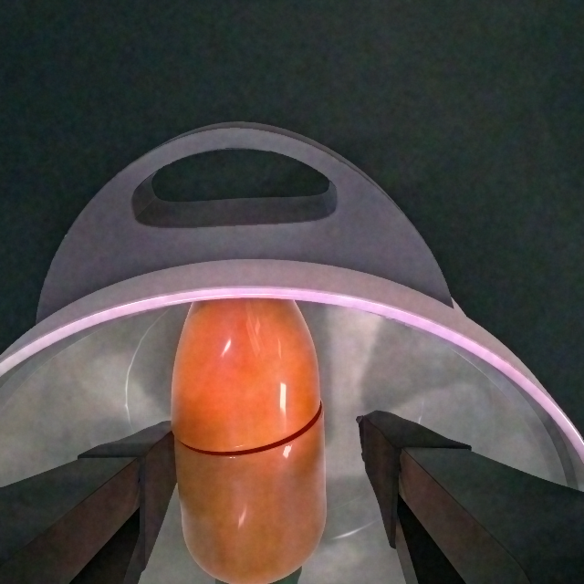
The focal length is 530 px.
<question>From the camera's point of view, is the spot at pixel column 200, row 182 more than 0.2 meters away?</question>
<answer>no</answer>
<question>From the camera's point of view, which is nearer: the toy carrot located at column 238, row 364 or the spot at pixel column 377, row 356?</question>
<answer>the toy carrot located at column 238, row 364</answer>
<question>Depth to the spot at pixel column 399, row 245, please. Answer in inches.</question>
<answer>2.9 inches</answer>
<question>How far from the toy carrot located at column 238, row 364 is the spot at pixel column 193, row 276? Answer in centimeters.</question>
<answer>3.4 centimeters</answer>
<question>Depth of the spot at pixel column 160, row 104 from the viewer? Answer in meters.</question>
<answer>0.112 meters</answer>
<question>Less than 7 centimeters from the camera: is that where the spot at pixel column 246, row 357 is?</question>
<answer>no</answer>
